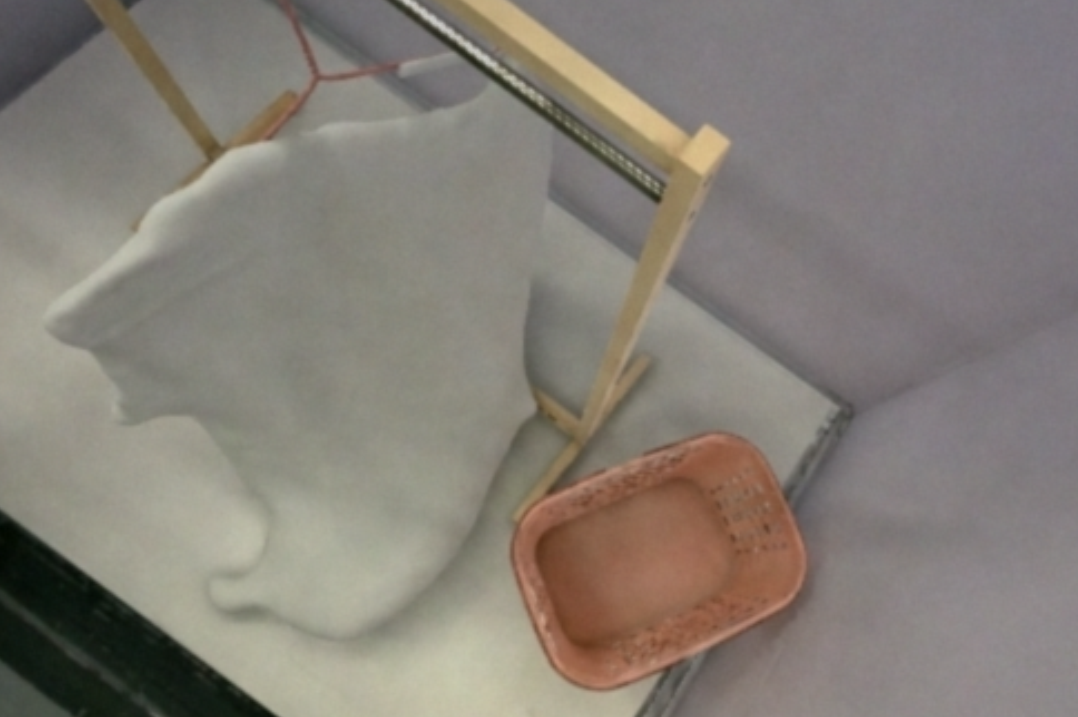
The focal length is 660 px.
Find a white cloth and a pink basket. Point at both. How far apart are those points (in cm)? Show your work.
White cloth: pixel (390, 433), depth: about 72.8 cm
Pink basket: pixel (671, 539), depth: about 84.7 cm
Offset across the image: about 35.0 cm
Depth offset = 84.7 - 72.8 = 11.9 cm
Distance = sqrt(offset across the image^2 + depth offset^2) = sqrt(35.0^2 + 11.9^2) = 37.0 cm
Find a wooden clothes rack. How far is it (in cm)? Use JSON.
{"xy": [675, 203], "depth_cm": 29.7}
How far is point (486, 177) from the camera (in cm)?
54.3
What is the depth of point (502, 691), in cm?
77.9
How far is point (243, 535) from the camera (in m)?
0.779
